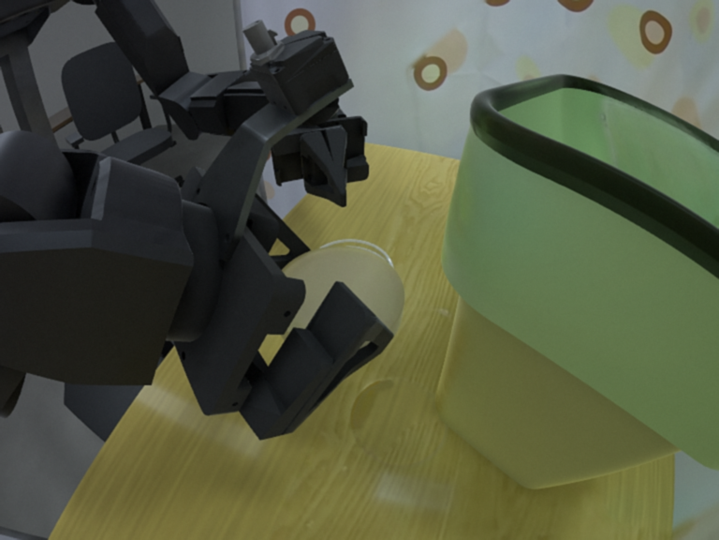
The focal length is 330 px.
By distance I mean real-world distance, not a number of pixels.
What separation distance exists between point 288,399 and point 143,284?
0.065 m

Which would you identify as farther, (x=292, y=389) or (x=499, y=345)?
(x=499, y=345)

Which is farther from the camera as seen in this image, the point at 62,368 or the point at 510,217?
the point at 510,217

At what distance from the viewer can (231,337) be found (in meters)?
0.101

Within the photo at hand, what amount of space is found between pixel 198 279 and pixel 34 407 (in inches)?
66.79

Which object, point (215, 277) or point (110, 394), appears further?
point (110, 394)

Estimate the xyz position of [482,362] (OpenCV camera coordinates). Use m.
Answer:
(0.076, 0.057, 0.190)

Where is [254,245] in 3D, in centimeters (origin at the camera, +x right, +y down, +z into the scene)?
(-3.4, -0.8, 10.3)

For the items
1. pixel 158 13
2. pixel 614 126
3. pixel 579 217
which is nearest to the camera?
pixel 579 217

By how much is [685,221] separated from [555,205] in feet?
0.147

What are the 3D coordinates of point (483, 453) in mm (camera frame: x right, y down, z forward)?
(117, 173, 263)

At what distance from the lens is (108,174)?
0.075 m

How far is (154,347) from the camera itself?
0.288 feet

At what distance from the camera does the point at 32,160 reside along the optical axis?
61 millimetres

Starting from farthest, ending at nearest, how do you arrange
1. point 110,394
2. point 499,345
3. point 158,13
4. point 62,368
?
1. point 110,394
2. point 158,13
3. point 499,345
4. point 62,368

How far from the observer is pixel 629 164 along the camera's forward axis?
0.662ft

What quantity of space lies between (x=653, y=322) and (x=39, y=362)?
191 mm

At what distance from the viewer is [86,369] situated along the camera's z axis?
74mm

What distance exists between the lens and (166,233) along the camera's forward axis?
0.082m

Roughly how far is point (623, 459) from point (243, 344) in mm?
213

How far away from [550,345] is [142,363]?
15.1 centimetres

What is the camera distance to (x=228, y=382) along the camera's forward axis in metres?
0.100

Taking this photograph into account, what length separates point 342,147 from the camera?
11.35 inches
